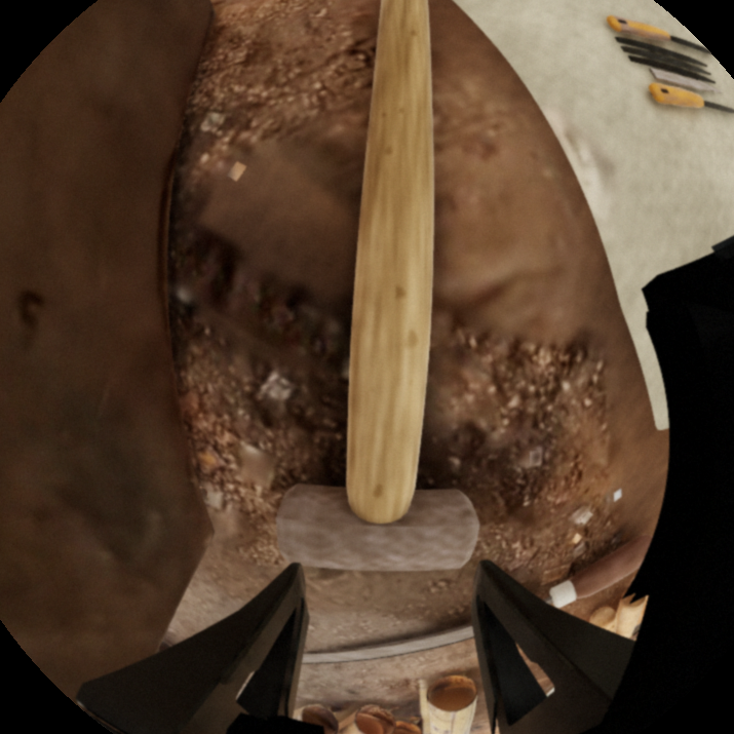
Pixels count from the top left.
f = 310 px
In this image, is the surface at column 654, row 410 over 11 cm away from the camera? Return a boolean. true
I'd like the distance from the camera to the hollow tube at column 456, row 703. No need to be exact. Answer in a sentence. I'd estimate 22 cm.
depth from camera for the hammer at column 404, row 169
No need to be exact. Answer in a sentence. It's 11 cm away.
The surface at column 108, row 484 and the surface at column 36, row 343: which of them is farther from the lens? Tell me briefly. The surface at column 108, row 484.
Taking 9 cm as the threshold, is the surface at column 570, row 105 beyond it from the camera? Return a boolean. true
Estimate how far from the lens the surface at column 97, row 307 is. No need to be exact. Tell me briefly. Depth: 9 cm.
